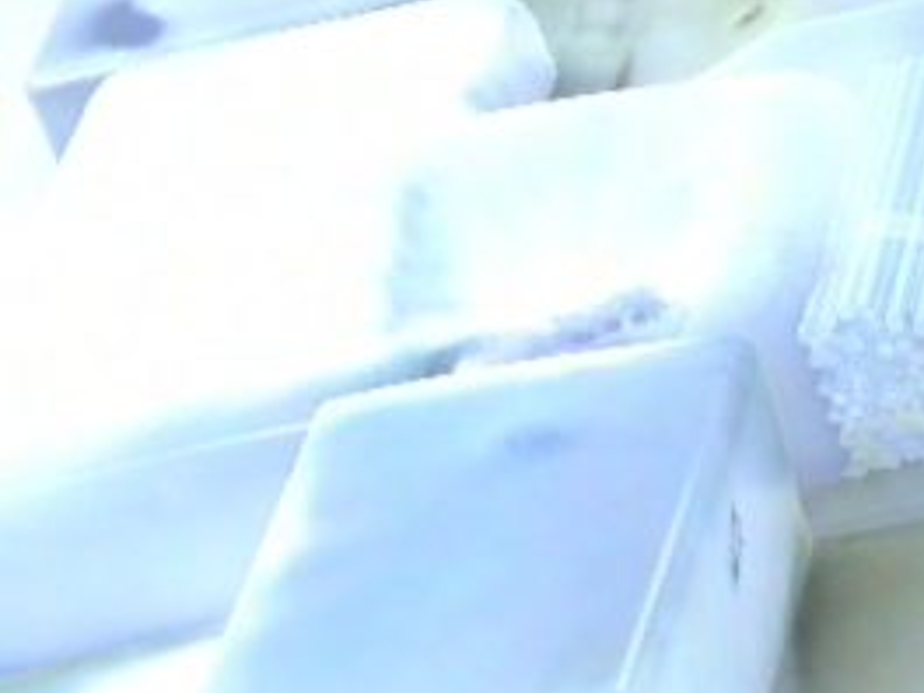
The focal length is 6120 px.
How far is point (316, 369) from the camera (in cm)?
252.8
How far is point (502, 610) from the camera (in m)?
2.288
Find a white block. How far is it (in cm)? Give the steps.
Position in the image: (579, 659)
Edges: (231, 612), (794, 612)
Apparent size = 794 - 231 = 563 px
Actual size ≈ 22.1 cm
Depth = focal length · actual size / apparent size = 6120 · 22.1 / 563 = 240.2 cm
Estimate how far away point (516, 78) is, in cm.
285.8
